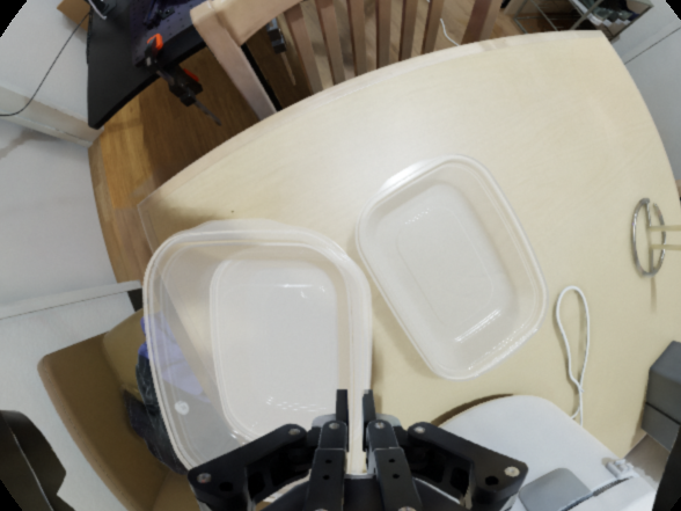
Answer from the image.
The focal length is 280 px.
[request] How far is the spot at (587, 140) to the plastic container located at (470, 232)?
[reply] roughly 261 millimetres
[request] how far apart the paper towel holder located at (661, 230) and the wooden chair located at (236, 21)
[reply] roughly 669 millimetres
[request] Depth check: is the spot at (459, 9) in front of the plastic container located at (470, 232) from the camera's point of view? Answer yes or no.
[reply] no
[request] What is the Euclidean distance between the spot at (290, 446) and the spot at (346, 410)?
[reply] roughly 40 millimetres
[request] How far away from the viewer does the spot at (558, 162) sit?
[reply] roughly 280 millimetres
